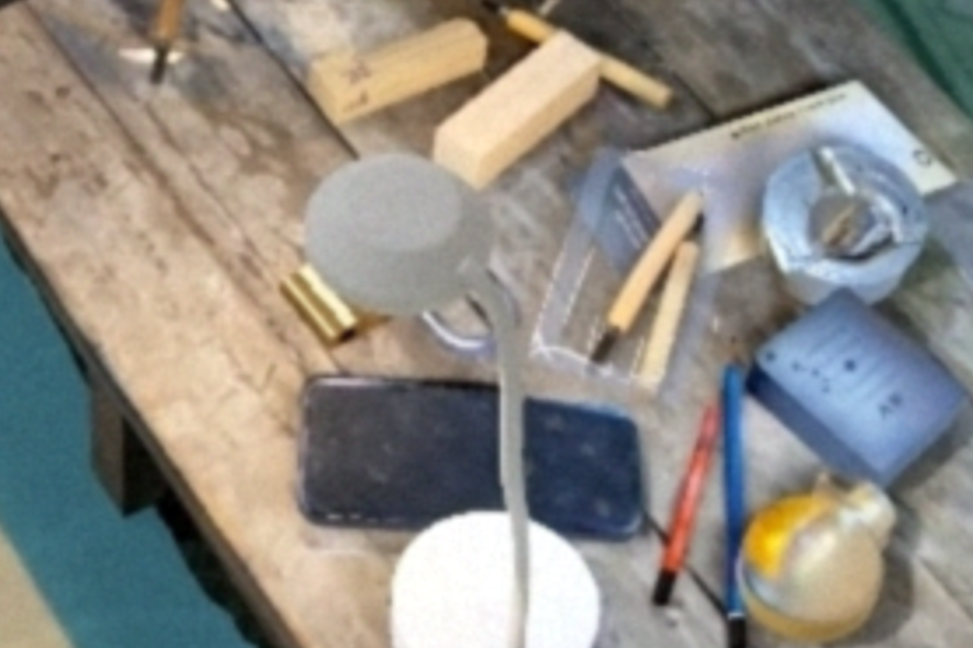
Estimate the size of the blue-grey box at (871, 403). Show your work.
Physical span ≈ 9.3 cm
Opposite edges: (787, 329), (923, 450)
Span in the image = √((923 − 787)² + (450 − 329)²) = 182 px
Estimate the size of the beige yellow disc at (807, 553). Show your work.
Physical span ≈ 6.8 cm
Opposite edges: (746, 538), (884, 572)
Span in the image = √((884 − 746)² + (572 − 538)²) = 142 px
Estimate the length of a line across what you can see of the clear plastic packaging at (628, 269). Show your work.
Physical span ≈ 8.3 cm
Opposite edges: (563, 250), (713, 295)
Span in the image = √((713 − 563)² + (295 − 250)²) = 157 px
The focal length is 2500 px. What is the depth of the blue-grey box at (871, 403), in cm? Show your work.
Distance = focal length × physical span / span in the image = 2500 × 9.3 / 182 = 127.7 cm
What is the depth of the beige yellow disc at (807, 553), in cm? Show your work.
Distance = focal length × physical span / span in the image = 2500 × 6.8 / 142 = 119.7 cm
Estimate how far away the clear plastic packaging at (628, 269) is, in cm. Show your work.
Distance = focal length × physical span / span in the image = 2500 × 8.3 / 157 = 132.2 cm
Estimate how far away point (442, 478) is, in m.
1.273
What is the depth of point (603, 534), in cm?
125.7
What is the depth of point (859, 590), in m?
1.220
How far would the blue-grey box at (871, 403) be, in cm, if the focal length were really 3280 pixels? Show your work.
Distance = focal length × physical span / span in the image = 3280 × 9.3 / 182 = 167.6 cm
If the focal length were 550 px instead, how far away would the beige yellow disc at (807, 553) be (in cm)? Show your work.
Distance = focal length × physical span / span in the image = 550 × 6.8 / 142 = 26.3 cm
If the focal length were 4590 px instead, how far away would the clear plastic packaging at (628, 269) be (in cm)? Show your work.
Distance = focal length × physical span / span in the image = 4590 × 8.3 / 157 = 242.7 cm
